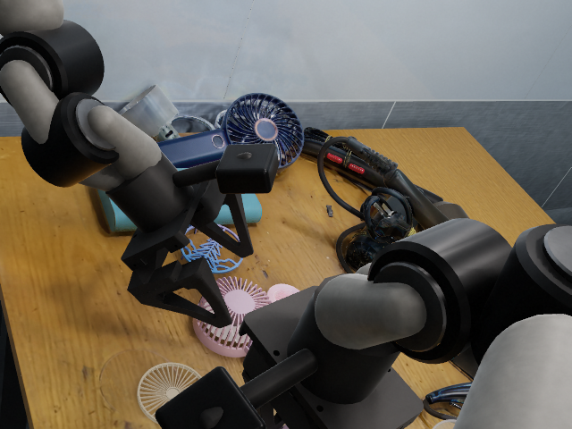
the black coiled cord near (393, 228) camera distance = 0.696 m
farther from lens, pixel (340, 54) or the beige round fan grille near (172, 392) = pixel (340, 54)
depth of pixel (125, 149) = 0.500 m
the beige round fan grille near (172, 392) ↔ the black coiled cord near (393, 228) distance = 0.281 m
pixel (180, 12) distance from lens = 0.765 m
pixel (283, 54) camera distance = 0.877 m
